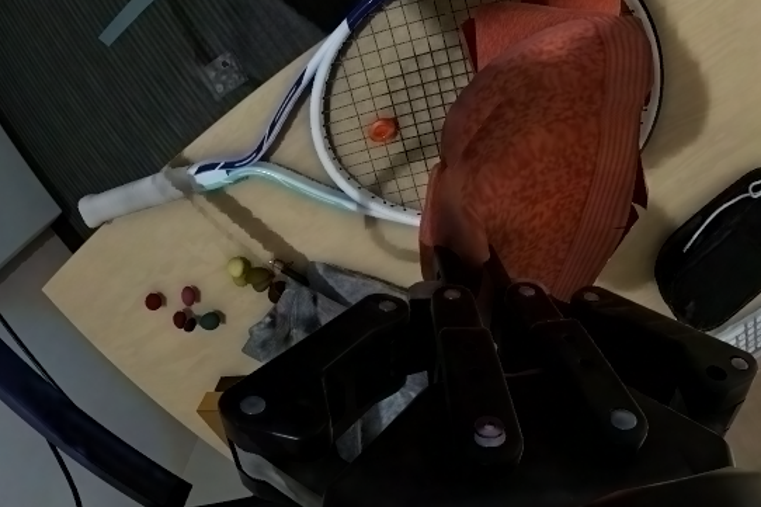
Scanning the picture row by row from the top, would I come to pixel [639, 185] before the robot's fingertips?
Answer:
Yes.
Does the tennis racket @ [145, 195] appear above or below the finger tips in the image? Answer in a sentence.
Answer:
The tennis racket @ [145, 195] appears above the finger tips in the image.
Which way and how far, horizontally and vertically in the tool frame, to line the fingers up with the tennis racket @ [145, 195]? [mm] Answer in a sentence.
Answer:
In the tool frame, pointing the fingers straight at the tennis racket @ [145, 195] calls for a shift of 300 millimeters left and 70 millimeters down.
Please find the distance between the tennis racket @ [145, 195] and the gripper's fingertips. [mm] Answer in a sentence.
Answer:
The distance separating the tennis racket @ [145, 195] from the fingertips is 429 millimeters.
